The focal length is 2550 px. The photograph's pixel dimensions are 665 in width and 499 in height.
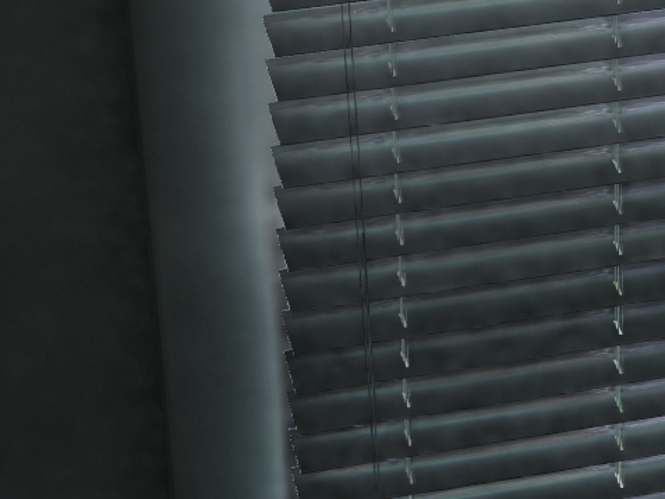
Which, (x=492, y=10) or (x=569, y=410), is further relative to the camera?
(x=569, y=410)

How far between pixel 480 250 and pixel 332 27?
0.944ft

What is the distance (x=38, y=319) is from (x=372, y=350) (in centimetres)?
32.8

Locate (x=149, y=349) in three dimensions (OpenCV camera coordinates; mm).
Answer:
(-180, 98, 2507)

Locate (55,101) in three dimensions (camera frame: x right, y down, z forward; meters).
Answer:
(-0.260, -0.139, 2.390)

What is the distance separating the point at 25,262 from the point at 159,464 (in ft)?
0.86

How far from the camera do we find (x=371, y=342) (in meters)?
2.44

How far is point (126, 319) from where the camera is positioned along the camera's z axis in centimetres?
249.0

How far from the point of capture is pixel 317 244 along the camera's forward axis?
7.979 ft

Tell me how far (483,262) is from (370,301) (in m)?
0.12

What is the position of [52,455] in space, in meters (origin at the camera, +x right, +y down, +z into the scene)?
(-0.277, 0.204, 2.525)

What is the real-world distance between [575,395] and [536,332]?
93 millimetres

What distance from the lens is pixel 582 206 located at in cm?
248.5

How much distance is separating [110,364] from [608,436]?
513 mm

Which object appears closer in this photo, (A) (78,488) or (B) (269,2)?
(B) (269,2)

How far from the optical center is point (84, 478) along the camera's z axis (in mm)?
2543

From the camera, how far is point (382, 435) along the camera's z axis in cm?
252.9

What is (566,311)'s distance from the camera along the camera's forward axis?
2496 millimetres

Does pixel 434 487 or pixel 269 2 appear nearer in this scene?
pixel 269 2

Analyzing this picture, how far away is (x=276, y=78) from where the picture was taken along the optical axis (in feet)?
7.74

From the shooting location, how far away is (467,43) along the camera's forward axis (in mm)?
2405
